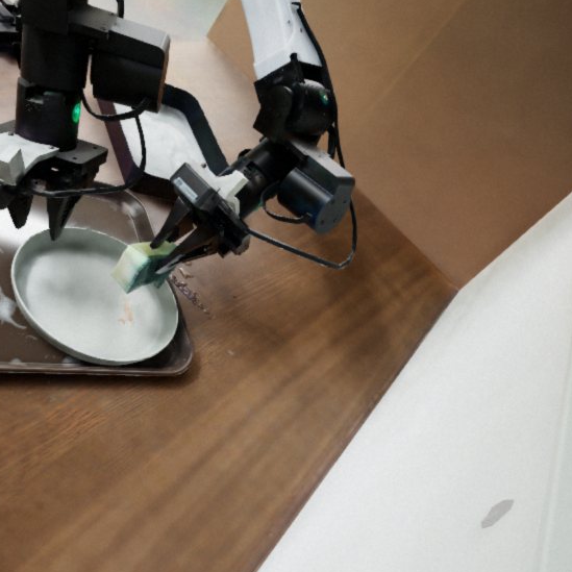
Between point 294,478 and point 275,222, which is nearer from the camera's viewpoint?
point 294,478

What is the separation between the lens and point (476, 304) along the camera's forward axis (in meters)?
0.910

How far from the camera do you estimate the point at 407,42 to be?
4.023 feet

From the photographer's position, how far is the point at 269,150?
677mm

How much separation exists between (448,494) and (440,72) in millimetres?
1045

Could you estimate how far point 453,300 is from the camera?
1.230m

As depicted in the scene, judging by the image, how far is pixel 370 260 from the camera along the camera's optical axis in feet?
3.772

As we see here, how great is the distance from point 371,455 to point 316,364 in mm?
249

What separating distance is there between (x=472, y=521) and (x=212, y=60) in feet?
4.059

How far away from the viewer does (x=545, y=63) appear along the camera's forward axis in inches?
44.29

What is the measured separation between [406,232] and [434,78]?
31.7 centimetres

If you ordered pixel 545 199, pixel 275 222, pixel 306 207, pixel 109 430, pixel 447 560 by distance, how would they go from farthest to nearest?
pixel 545 199, pixel 275 222, pixel 306 207, pixel 109 430, pixel 447 560

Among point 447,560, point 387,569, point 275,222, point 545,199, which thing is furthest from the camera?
point 545,199

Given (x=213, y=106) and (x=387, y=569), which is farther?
(x=213, y=106)

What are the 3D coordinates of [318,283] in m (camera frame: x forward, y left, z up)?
(0.982, -0.052, 0.003)

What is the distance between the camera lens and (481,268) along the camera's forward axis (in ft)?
4.203

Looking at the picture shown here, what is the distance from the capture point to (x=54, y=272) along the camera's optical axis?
0.657 meters

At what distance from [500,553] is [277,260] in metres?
0.734

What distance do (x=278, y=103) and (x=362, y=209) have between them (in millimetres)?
669

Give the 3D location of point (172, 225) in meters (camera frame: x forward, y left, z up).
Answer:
(0.645, 0.120, 0.064)

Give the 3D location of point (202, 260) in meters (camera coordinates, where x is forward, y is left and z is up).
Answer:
(0.840, 0.115, 0.034)

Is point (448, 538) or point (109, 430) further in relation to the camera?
point (109, 430)

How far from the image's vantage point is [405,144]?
1.283 metres
